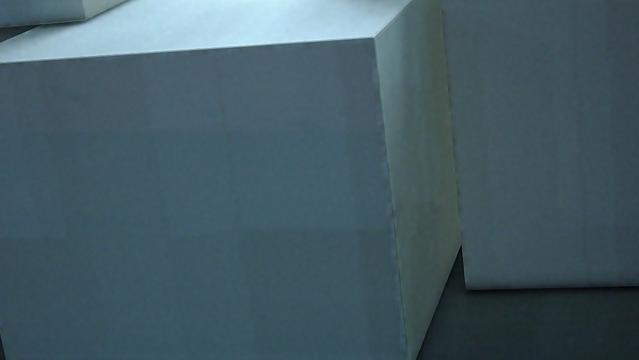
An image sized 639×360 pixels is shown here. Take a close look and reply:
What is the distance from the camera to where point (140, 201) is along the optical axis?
417 mm

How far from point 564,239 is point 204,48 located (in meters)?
0.162

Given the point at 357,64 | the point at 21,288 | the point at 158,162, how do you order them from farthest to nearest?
the point at 21,288
the point at 158,162
the point at 357,64

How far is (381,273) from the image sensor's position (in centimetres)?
40.2

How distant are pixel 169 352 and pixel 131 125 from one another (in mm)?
85

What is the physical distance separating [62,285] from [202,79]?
9.9 centimetres

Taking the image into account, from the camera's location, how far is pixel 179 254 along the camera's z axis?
420mm

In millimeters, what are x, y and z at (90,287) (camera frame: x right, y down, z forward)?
(-83, 39, 433)

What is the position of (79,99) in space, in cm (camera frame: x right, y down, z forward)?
(-8.2, -2.7, 41.0)

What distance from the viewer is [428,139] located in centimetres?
45.9

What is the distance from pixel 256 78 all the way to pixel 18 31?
174 mm

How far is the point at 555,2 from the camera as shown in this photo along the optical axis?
434mm

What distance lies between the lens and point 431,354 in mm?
428

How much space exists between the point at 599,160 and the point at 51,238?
0.204 metres

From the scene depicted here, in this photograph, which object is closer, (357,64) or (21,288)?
(357,64)

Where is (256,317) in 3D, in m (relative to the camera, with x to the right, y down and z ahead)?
(-0.022, 0.048, 0.420)

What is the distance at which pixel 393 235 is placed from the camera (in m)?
0.397

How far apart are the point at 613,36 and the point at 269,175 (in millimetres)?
136

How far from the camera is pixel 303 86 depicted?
1.273ft

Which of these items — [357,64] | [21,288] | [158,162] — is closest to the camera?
[357,64]

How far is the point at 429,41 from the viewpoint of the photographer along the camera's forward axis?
46.8 centimetres

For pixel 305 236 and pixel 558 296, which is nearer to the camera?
pixel 305 236

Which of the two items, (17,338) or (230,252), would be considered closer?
(230,252)
